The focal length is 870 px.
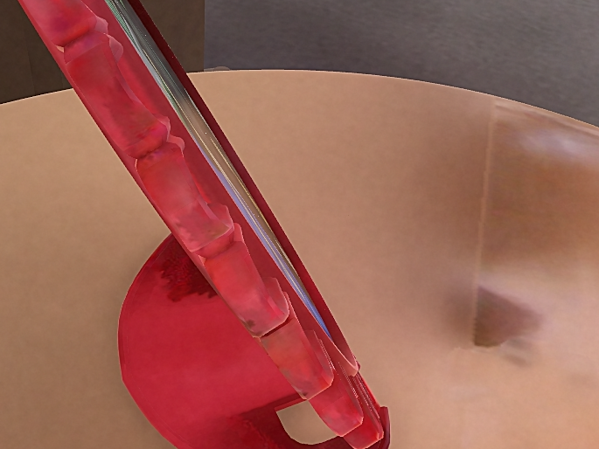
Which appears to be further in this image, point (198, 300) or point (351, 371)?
point (198, 300)

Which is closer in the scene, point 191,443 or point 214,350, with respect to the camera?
point 191,443

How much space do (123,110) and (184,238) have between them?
2.2cm

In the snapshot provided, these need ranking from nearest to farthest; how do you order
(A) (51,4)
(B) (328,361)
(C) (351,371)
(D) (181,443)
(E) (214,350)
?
(A) (51,4), (B) (328,361), (C) (351,371), (D) (181,443), (E) (214,350)

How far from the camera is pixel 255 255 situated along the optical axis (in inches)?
6.53

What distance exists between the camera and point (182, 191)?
5.54 inches

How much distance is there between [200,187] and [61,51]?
3.3cm

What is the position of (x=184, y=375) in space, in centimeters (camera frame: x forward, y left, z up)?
(32.3, 4.1, -5.5)

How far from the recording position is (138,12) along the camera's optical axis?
0.32m

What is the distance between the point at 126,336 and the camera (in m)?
0.33

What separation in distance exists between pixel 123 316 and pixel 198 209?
0.21 metres

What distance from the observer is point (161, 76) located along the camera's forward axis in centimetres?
23.7

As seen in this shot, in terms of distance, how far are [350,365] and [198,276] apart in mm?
158

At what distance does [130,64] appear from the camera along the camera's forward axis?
152mm

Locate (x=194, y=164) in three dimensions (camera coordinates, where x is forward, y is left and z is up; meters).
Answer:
(0.156, 0.018, 0.011)

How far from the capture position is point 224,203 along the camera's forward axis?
0.524 feet

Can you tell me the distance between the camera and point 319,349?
17.9 centimetres
